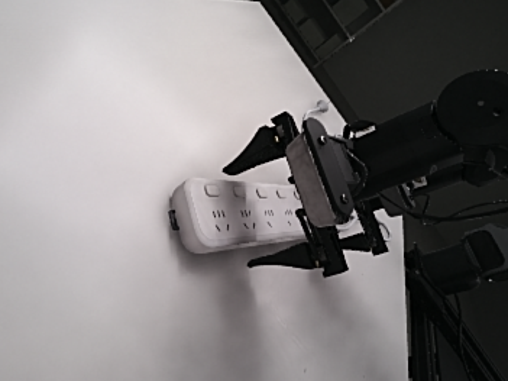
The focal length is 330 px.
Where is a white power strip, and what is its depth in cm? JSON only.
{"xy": [214, 206], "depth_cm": 32.2}
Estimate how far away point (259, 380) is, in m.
0.294
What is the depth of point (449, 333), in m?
0.709
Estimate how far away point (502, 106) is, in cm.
22.7
